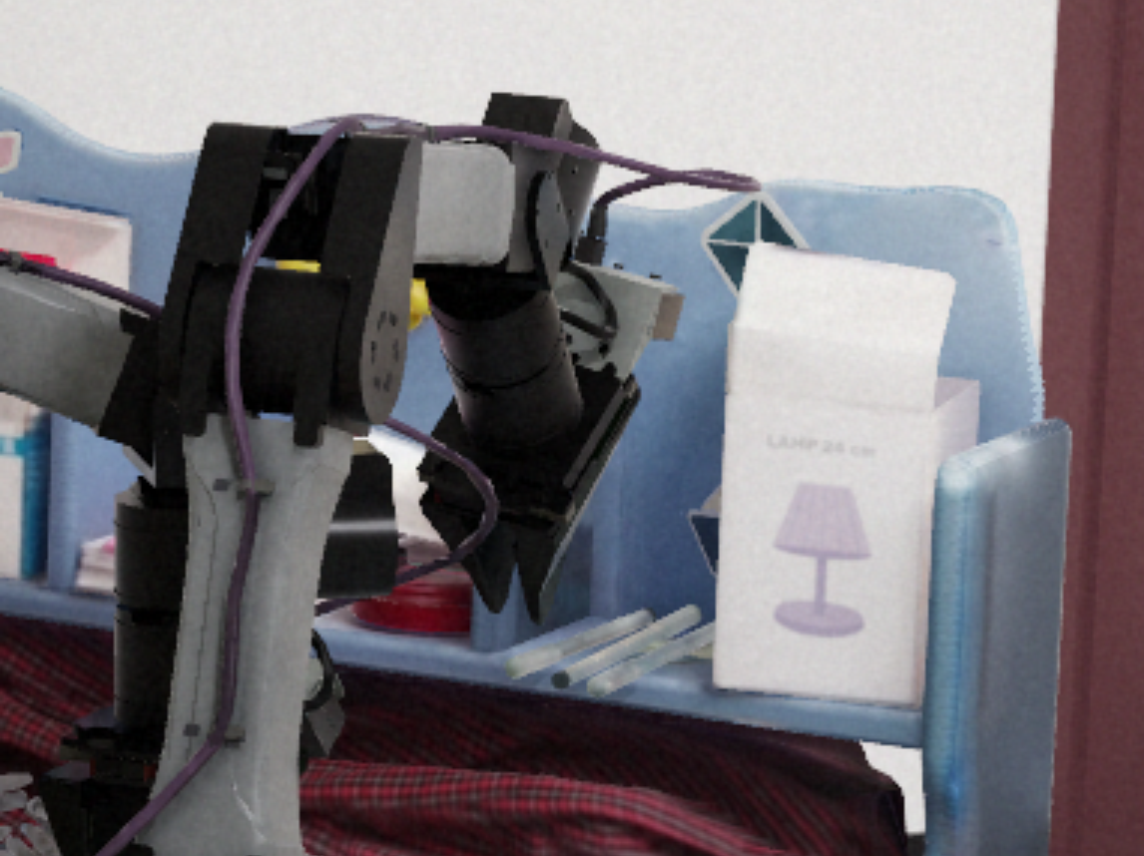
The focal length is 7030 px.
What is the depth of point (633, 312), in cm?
336.0
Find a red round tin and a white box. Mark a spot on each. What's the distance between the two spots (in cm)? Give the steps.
Red round tin: pixel (369, 612), depth ~ 349.0 cm
White box: pixel (810, 489), depth ~ 336.9 cm
Offset in the image plane ~ 23.1 cm
Depth offset = 349.0 - 336.9 = 12.1 cm
Straight-line distance = sqrt(offset in the image plane**2 + depth offset**2) = sqrt(23.1**2 + 12.1**2) = 26.1 cm
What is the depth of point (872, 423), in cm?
335.6
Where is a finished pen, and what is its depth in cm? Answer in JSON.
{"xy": [540, 653], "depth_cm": 341.1}
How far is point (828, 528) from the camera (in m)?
3.369
